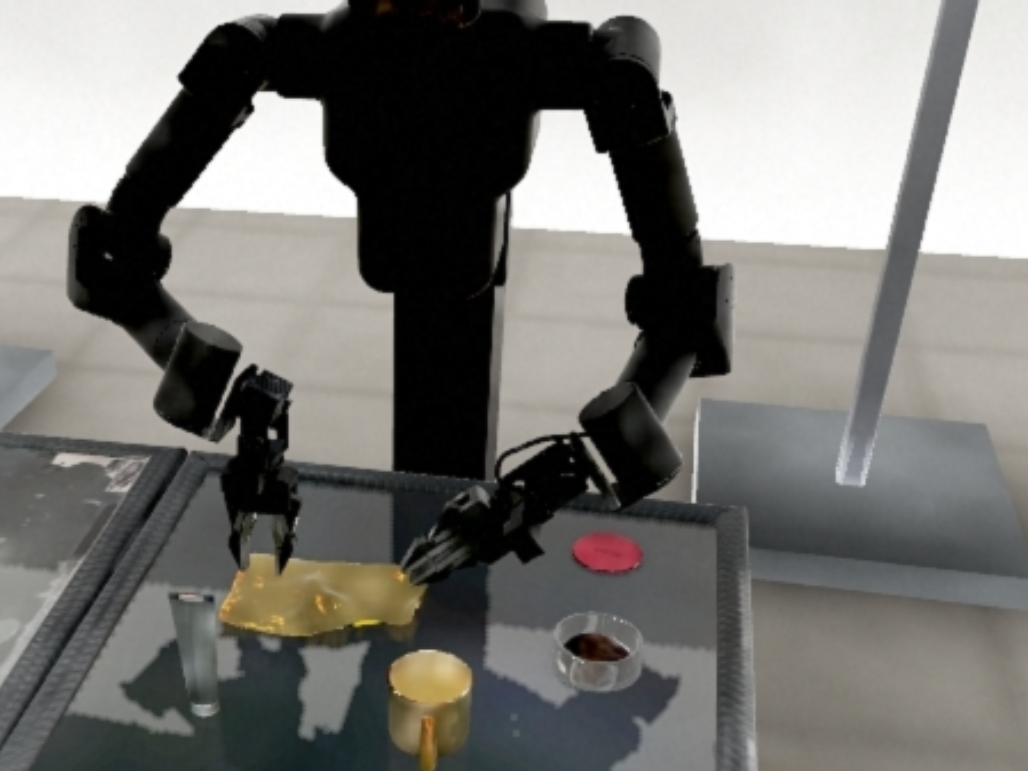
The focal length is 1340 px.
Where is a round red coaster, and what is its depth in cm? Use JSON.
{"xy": [628, 557], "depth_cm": 179.3}
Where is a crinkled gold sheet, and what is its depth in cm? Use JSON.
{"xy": [346, 589], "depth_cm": 174.0}
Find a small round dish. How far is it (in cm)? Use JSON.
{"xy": [584, 648], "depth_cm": 160.4}
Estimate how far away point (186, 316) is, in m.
1.664
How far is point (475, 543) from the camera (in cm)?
159.9
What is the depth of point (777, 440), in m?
3.321
